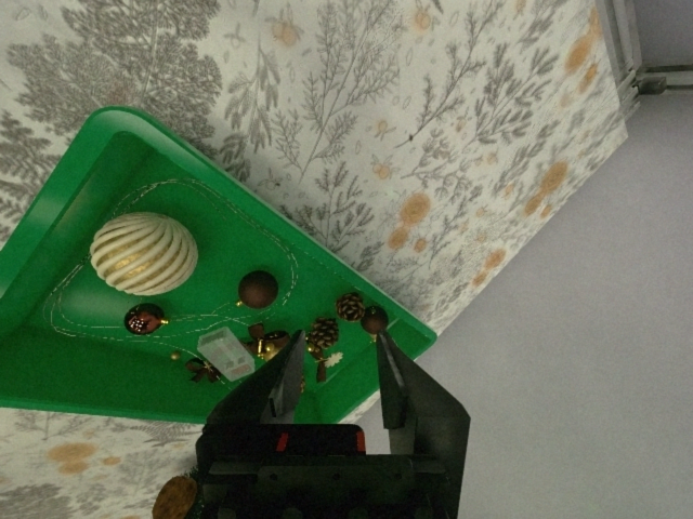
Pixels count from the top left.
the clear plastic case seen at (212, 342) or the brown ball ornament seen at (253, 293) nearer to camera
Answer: The brown ball ornament.
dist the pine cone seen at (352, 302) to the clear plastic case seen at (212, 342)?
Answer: 161 millimeters.
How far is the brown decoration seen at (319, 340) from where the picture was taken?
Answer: 303 millimeters.
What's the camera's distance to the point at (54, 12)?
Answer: 135 millimeters.
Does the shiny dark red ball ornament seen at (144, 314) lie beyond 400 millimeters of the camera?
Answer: No.
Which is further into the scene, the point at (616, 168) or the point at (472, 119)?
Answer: The point at (616, 168).
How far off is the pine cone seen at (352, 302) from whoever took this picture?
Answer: 297 millimeters.
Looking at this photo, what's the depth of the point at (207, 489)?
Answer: 79 millimeters.
